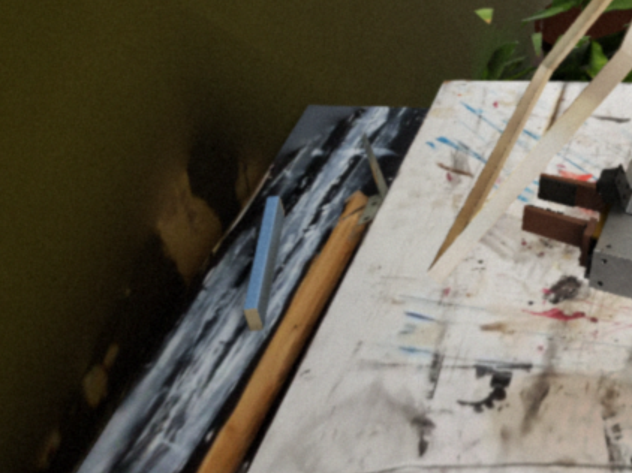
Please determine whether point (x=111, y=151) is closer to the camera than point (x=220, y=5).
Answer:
yes
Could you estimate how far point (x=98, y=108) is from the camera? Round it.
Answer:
116 cm
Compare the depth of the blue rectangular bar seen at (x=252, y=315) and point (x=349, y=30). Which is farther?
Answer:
point (x=349, y=30)
